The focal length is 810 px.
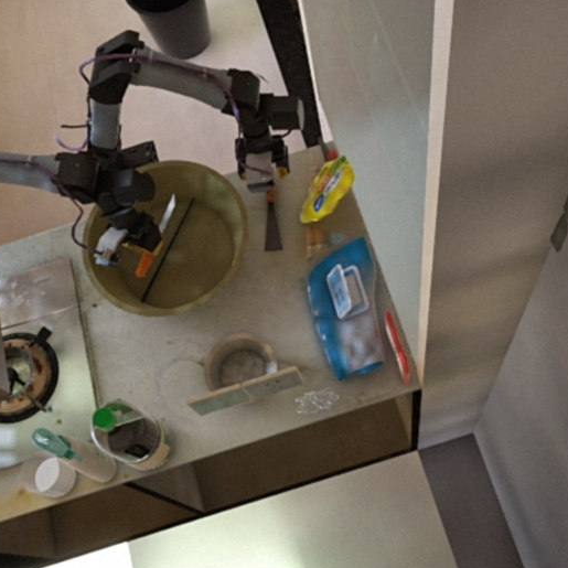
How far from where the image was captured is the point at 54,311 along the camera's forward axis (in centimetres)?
173.7

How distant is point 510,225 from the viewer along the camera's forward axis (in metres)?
0.940

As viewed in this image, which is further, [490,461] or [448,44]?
[490,461]

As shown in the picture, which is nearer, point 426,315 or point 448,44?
point 448,44

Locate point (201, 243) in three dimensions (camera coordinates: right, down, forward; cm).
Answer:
(-17.9, -8.8, 174.8)

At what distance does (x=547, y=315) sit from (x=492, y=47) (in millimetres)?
641

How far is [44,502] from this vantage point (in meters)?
1.600

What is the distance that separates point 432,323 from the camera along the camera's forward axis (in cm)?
120.9

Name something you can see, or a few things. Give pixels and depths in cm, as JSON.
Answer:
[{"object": "black bin", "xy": [175, 29], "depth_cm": 266.9}, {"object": "soy sauce bottle", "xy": [152, 439], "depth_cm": 147.4}, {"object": "blue wipes bag", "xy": [344, 324], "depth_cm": 160.5}, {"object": "slim red stick", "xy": [399, 352], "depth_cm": 151.4}, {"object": "utensil", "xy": [271, 223], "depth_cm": 174.0}]

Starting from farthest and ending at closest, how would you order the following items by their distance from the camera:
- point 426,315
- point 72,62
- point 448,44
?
1. point 72,62
2. point 426,315
3. point 448,44

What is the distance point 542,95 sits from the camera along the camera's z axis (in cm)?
68.9

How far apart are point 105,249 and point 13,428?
16.42 inches

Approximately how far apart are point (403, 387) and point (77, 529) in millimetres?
1134

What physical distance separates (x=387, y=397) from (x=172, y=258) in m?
0.547

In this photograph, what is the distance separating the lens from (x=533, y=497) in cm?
170.0

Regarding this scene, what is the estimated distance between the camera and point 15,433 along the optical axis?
5.409 ft

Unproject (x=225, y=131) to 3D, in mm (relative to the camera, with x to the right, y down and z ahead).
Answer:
(-197, -513, 2719)

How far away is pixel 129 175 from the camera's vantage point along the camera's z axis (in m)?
1.511
